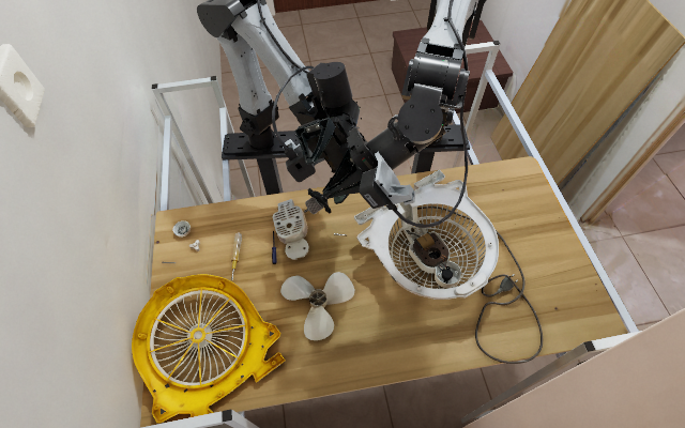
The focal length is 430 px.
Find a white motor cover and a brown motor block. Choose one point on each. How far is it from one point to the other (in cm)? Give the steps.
White motor cover: pixel (295, 239), depth ≈ 97.0 cm
Brown motor block: pixel (427, 239), depth ≈ 93.4 cm
Offset in the image plane ≈ 29.0 cm
Depth offset = 97.0 - 93.4 = 3.6 cm
Total distance = √(offset in the image plane² + depth offset²) = √(29.0² + 3.6²) = 29.2 cm
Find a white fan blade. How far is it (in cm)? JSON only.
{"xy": [317, 323], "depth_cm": 87.3}
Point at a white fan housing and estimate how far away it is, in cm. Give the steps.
Pixel: (377, 238)
Edges: (381, 261), (496, 235)
Size in the image = √((496 - 381)² + (261 - 235)²) = 118 px
Physical size ≈ 24.3 cm
Depth = focal length · physical size / size in the image = 430 · 24.3 / 118 = 88.6 cm
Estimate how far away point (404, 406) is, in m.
1.643
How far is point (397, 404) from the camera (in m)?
1.646
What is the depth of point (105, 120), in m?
0.878
